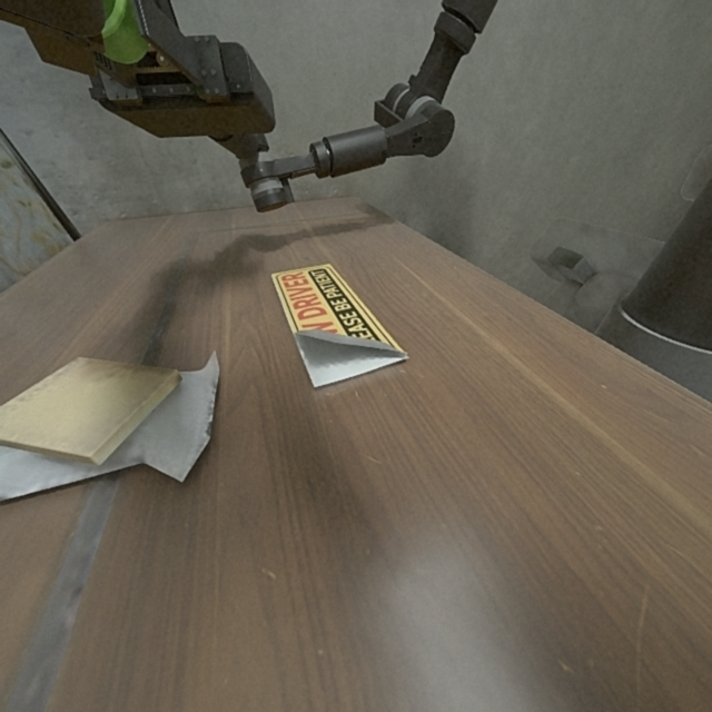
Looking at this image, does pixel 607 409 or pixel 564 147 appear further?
pixel 564 147

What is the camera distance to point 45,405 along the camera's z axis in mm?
189

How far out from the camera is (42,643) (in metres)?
0.130

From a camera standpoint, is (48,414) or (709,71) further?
(709,71)

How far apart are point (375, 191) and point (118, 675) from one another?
1073 millimetres

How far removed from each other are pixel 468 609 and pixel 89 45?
308 millimetres

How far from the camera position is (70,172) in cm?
67.0

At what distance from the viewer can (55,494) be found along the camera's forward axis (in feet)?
0.605

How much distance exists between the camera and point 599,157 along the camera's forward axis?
3.623 feet

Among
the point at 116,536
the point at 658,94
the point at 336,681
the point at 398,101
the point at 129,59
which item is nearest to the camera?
the point at 336,681

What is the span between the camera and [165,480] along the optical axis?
19.0 centimetres

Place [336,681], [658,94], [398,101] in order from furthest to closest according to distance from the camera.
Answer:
[658,94] > [398,101] > [336,681]

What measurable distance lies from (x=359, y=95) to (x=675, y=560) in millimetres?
1046

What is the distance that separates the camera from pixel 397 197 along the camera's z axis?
3.119ft

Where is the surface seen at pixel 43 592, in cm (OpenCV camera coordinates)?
(-16.7, 12.7, 14.5)

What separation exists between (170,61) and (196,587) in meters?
0.351

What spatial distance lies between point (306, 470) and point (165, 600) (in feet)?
0.310

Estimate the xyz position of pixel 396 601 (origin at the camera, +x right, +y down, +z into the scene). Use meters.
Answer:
(0.021, 0.125, 0.138)

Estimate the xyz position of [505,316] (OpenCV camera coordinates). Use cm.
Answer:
(18.4, -4.9, 33.3)

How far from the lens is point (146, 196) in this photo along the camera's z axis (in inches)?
29.16

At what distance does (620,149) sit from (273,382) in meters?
1.689

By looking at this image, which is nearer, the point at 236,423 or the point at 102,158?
the point at 236,423

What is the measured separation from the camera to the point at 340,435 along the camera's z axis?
21.3 centimetres
